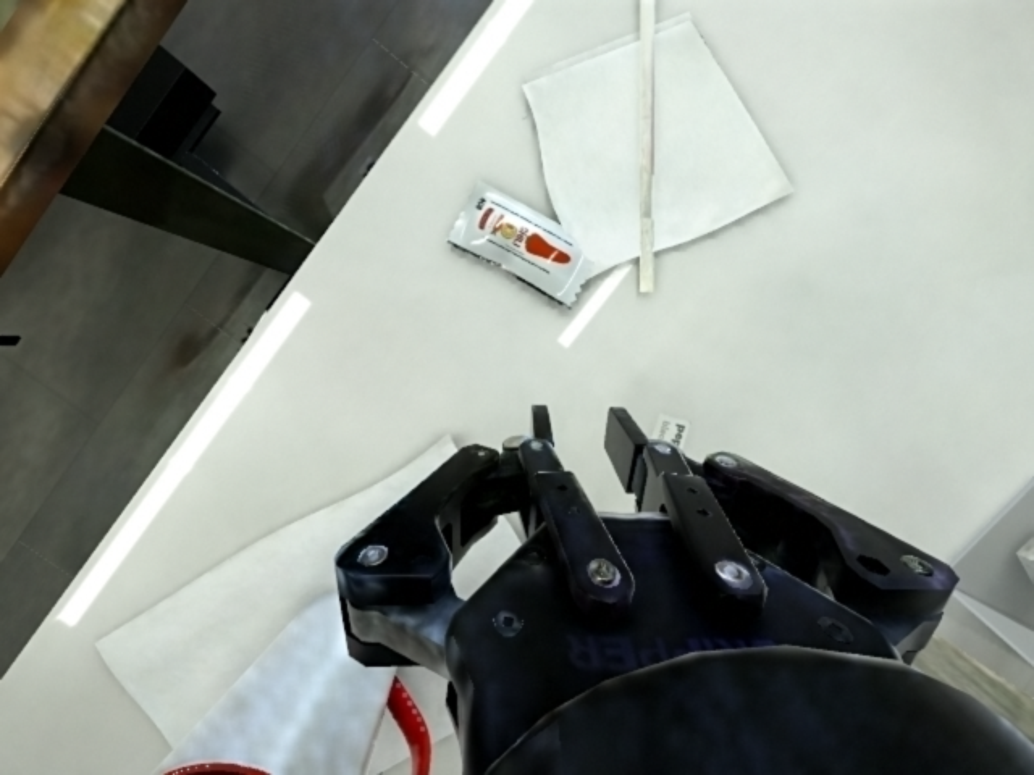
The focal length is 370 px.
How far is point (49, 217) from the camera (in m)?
1.049
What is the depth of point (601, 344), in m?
0.238
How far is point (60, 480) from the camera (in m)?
1.118
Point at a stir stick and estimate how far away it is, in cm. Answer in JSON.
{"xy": [648, 201], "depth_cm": 22.6}
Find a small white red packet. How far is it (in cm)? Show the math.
Location: (503, 234)
Opposite edges: (463, 211), (584, 277)
Size in the image = √((584 − 463)² + (277 − 211)²) = 138 px
Physical size ≈ 8.6 cm
Distance = focal length × physical size / size in the image = 370 × 8.6 / 138 = 23.1 cm
